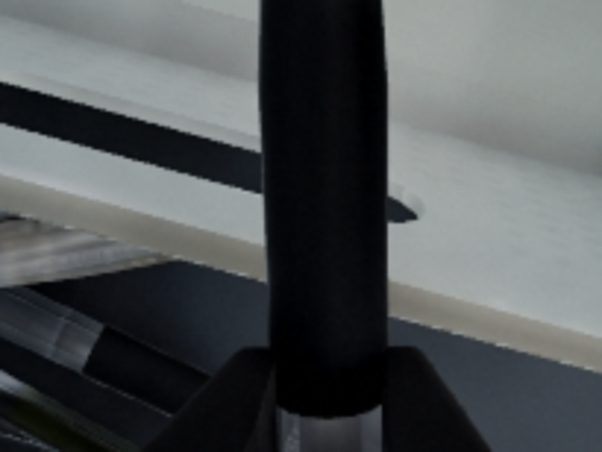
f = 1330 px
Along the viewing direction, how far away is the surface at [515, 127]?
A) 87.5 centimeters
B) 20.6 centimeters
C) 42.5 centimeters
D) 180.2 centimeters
B) 20.6 centimeters
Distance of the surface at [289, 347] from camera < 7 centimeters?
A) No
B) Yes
A) No
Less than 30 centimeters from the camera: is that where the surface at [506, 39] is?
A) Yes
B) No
A) Yes
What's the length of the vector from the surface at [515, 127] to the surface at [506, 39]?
1.4 centimeters.
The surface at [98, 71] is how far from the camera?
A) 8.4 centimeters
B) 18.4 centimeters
B) 18.4 centimeters
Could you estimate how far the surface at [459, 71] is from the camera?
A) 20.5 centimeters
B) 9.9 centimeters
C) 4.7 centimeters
A) 20.5 centimeters
